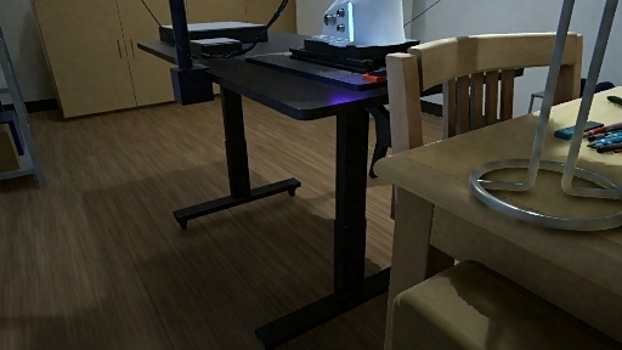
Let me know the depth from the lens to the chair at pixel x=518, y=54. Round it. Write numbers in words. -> seventy-one centimetres
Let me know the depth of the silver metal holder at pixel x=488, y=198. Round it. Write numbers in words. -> thirty-six centimetres
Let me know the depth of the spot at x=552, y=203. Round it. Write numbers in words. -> thirty-seven centimetres
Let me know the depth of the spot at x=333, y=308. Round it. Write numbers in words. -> one hundred twenty centimetres
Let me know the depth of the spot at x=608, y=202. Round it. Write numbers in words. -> thirty-seven centimetres
